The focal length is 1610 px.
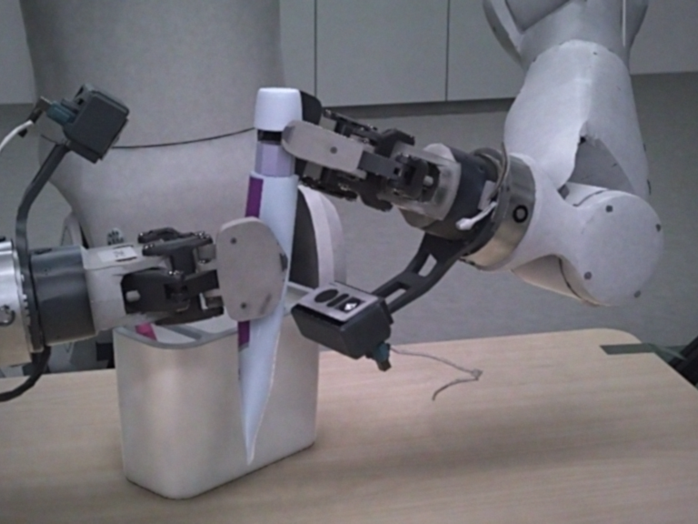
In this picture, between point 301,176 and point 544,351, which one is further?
point 544,351

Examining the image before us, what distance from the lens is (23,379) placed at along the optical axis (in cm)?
128.7

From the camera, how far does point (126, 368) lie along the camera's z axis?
107.6 cm

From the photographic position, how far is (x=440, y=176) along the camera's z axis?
99.4cm

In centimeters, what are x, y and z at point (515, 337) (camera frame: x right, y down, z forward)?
(14.3, 6.5, 138.4)

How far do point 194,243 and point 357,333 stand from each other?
12.6cm

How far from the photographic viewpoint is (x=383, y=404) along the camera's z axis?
4.083 feet

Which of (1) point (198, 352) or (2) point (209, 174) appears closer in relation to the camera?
(1) point (198, 352)

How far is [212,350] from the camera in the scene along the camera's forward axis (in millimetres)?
1061

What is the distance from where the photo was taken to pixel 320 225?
1439 mm

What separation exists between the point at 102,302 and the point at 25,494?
0.223m

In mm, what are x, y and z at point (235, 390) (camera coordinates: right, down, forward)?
(-76, 87, 1088)

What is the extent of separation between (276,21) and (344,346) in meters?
0.467

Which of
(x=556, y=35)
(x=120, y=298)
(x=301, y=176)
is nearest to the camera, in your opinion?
(x=120, y=298)

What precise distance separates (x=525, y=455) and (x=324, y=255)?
344 mm

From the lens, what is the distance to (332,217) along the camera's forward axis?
145.4cm

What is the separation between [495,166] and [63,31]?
45.3 cm

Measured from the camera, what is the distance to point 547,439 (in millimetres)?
1184

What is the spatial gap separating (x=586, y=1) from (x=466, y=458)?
0.378 metres

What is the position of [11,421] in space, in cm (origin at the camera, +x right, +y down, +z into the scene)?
(-25.3, 12.0, 120.8)

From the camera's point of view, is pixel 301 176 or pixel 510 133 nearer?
pixel 301 176

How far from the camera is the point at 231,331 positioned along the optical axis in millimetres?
1072

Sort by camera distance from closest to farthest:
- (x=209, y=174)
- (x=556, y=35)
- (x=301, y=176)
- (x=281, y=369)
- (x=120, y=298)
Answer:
(x=120, y=298) < (x=301, y=176) < (x=281, y=369) < (x=556, y=35) < (x=209, y=174)
